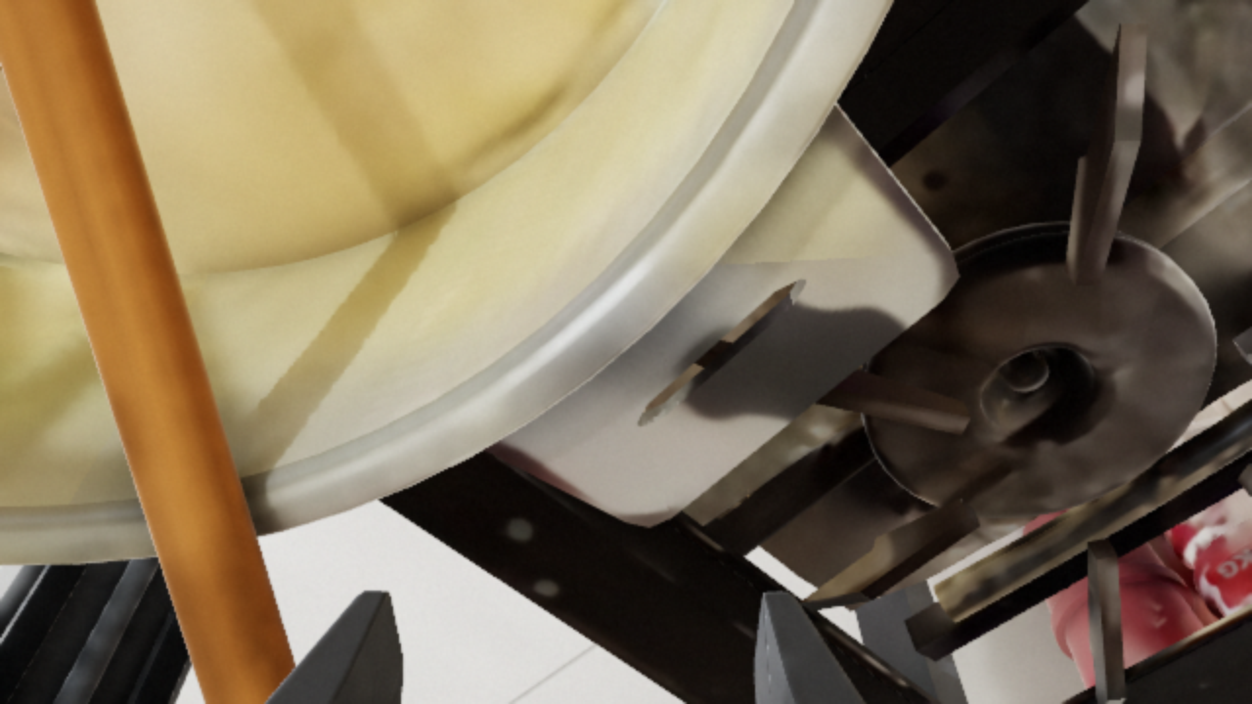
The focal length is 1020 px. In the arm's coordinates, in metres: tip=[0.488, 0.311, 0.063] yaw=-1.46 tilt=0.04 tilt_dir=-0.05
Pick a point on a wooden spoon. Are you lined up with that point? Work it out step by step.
Wooden spoon: at (94, 218)
Spot straight below the gripper: (590, 342)
Error right in the image ≈ -0.080 m
Error up in the image ≈ 0.015 m
Image right, in the arm's axes = (cos(yaw), sin(yaw)) = (cos(-1.46), sin(-1.46)) = (0.111, -0.994)
Image up, in the arm's axes = (-sin(yaw), cos(yaw)) = (0.994, 0.111)
Move = error right × image right + error up × image up = -0.080 × (0.111, -0.994) + 0.015 × (0.994, 0.111) = (0.006, 0.081) m
New position = tip + move = (0.488, 0.311) + (0.006, 0.081) = (0.494, 0.392) m
Length of the move = √(0.006² + 0.081²) = 0.081 m
Lined up (within 0.02 m)? 0.081 ≥ 0.02, so no
